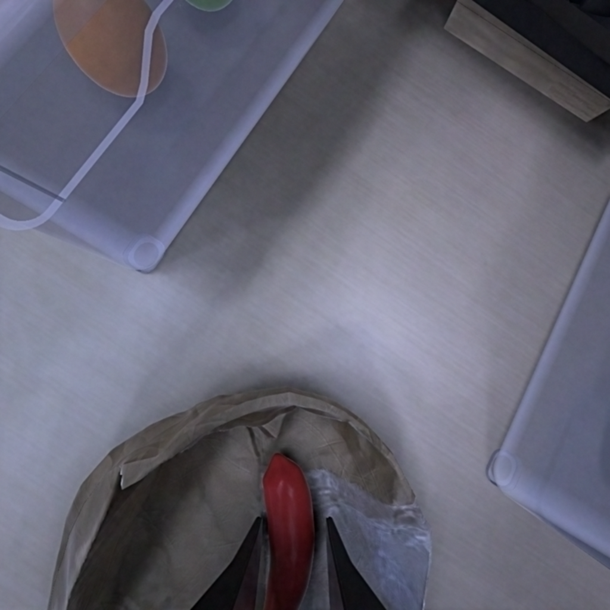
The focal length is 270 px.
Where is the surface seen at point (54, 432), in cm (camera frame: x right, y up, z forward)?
(-12.5, -6.3, 13.3)

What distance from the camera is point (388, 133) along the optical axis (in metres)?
0.17

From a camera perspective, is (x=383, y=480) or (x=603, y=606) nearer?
(x=383, y=480)

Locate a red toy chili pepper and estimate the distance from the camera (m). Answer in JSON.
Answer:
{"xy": [291, 520], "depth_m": 0.117}

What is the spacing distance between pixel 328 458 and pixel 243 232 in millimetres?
129

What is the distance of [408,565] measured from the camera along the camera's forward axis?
0.12m

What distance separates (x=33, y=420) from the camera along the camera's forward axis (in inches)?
5.23

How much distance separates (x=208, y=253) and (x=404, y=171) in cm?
13.0

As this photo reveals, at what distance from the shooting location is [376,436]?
102 mm

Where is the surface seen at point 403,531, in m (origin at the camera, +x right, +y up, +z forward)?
(0.043, -0.099, 0.117)

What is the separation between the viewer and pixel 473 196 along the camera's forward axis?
17.0 cm

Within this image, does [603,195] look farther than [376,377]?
Yes

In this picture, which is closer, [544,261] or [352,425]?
[352,425]

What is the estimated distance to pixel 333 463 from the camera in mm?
132

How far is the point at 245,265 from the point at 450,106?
170 mm

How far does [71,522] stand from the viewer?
0.322 feet

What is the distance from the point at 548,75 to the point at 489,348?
180 millimetres

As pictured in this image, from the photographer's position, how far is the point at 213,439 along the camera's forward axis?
13.7 cm
